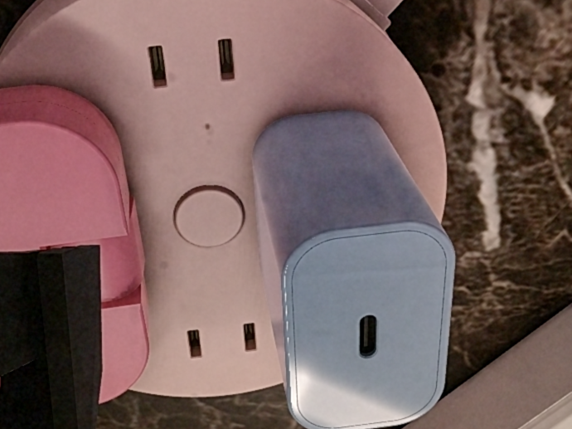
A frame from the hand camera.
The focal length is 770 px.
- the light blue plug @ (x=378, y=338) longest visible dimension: 5.8cm.
